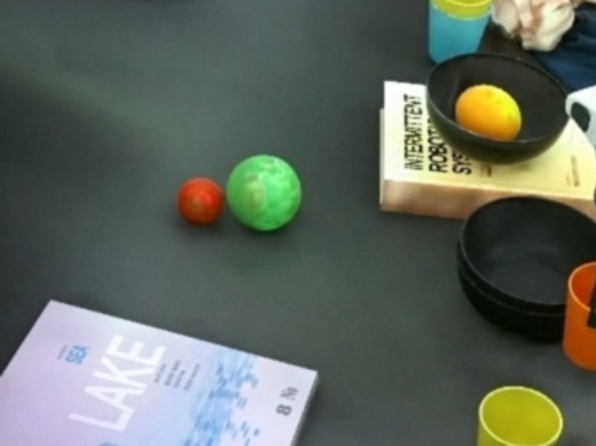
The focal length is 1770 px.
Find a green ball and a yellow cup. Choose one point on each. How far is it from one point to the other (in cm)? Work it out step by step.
Green ball: pixel (254, 193), depth: about 184.9 cm
Yellow cup: pixel (502, 443), depth: about 159.7 cm
Offset in the image plane: about 34.0 cm
Depth offset = 184.9 - 159.7 = 25.2 cm
Total distance = sqrt(offset in the image plane^2 + depth offset^2) = sqrt(34.0^2 + 25.2^2) = 42.3 cm
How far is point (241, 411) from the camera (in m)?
1.668
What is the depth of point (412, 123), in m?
2.020
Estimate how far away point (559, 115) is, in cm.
201.1
